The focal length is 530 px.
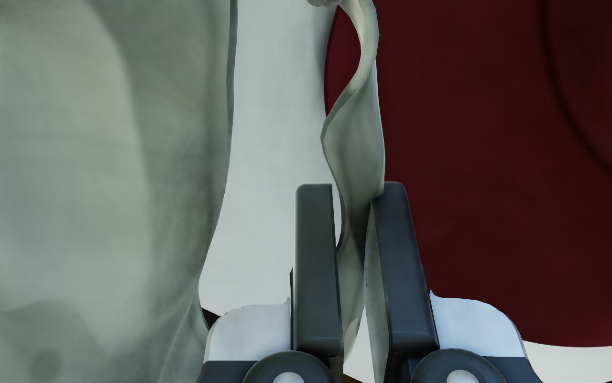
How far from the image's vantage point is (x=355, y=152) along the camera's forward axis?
0.265ft

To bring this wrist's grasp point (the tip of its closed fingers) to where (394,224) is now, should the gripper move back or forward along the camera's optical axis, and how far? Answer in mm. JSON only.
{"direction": "back", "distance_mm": 17}

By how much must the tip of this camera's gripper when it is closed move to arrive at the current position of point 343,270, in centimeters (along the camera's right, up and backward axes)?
(-0.1, -1.1, -0.4)

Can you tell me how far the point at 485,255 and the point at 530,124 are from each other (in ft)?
0.153

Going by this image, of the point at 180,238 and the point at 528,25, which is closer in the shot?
the point at 180,238

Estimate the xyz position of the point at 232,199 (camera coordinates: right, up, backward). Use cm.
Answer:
(-2.6, -0.3, -19.0)

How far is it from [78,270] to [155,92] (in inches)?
1.16

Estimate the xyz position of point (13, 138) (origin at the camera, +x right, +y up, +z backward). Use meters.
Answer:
(-0.043, 0.008, -0.077)

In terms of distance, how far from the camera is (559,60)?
0.477 feet

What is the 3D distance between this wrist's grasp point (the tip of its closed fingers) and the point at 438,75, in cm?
6.7

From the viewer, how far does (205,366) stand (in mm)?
71

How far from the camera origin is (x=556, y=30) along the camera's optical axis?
141 millimetres

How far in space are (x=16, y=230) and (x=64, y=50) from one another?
0.027 meters

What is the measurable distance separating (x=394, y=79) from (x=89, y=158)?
3.88 inches

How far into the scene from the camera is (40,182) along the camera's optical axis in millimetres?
78

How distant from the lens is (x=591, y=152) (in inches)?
6.25

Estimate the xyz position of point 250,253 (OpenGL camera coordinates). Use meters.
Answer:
(-0.021, -0.024, -0.203)

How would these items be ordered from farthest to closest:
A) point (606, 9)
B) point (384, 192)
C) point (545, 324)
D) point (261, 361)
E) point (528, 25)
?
1. point (545, 324)
2. point (528, 25)
3. point (606, 9)
4. point (384, 192)
5. point (261, 361)

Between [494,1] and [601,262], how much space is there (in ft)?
0.313

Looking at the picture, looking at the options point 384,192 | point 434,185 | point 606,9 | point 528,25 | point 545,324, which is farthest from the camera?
point 545,324

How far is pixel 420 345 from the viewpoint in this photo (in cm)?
7.1

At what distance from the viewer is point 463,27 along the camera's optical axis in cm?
14.6

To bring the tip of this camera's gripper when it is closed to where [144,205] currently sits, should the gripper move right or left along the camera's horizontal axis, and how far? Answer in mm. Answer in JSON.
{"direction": "left", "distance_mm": 32}

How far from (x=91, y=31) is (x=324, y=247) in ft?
0.150

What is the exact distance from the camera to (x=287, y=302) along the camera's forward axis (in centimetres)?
8.0

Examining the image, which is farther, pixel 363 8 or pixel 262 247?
pixel 262 247
